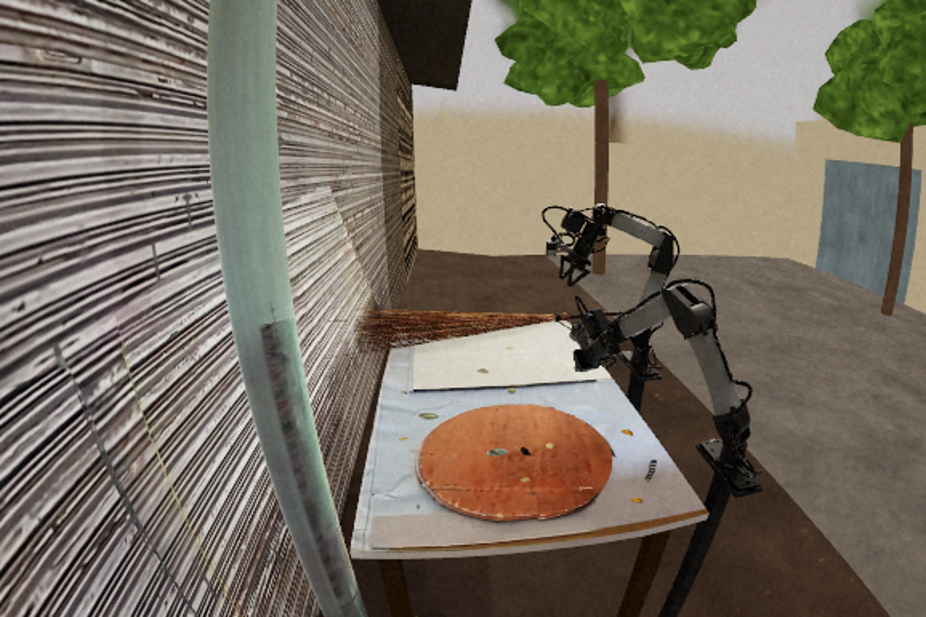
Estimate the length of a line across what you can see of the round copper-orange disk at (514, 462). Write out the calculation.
True span ≈ 46.6 cm
Edge pixels: (418, 462), (611, 462)
Span in the image = 611 − 418 = 193 px
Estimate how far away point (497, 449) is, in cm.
107.9
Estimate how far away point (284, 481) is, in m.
0.587
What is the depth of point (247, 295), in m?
0.492
